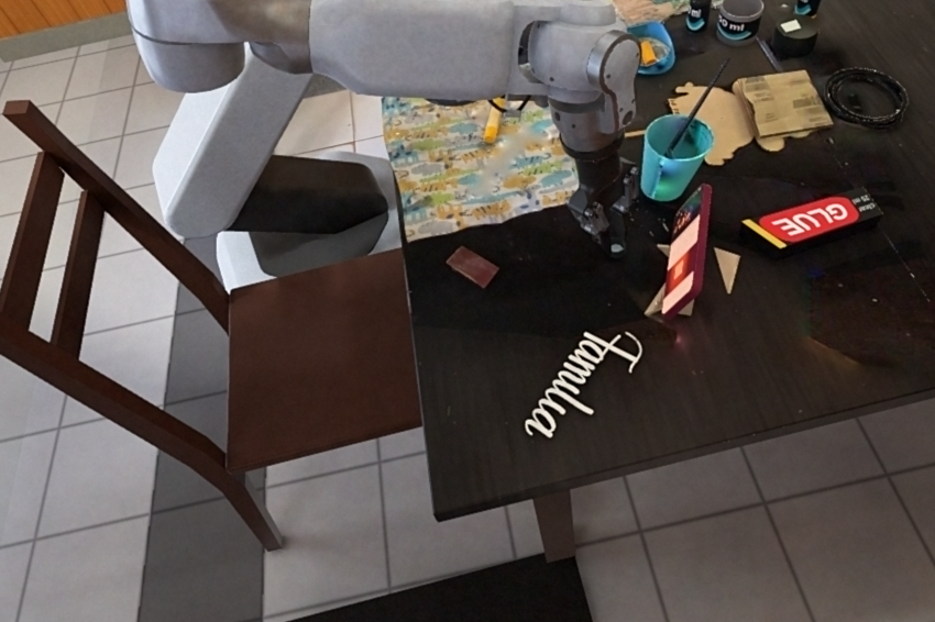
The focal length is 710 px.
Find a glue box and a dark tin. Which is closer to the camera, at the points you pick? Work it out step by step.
Glue box: at (796, 232), depth ≈ 85.1 cm
Dark tin: at (801, 28), depth ≈ 106.5 cm
Comparison: 85.1 < 106.5
Closer to the camera: glue box
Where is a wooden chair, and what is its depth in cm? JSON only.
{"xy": [315, 334], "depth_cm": 129.3}
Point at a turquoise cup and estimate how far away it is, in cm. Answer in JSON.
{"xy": [669, 182], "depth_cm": 89.6}
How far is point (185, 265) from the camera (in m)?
1.25
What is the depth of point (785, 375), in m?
0.77
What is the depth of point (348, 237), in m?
1.62
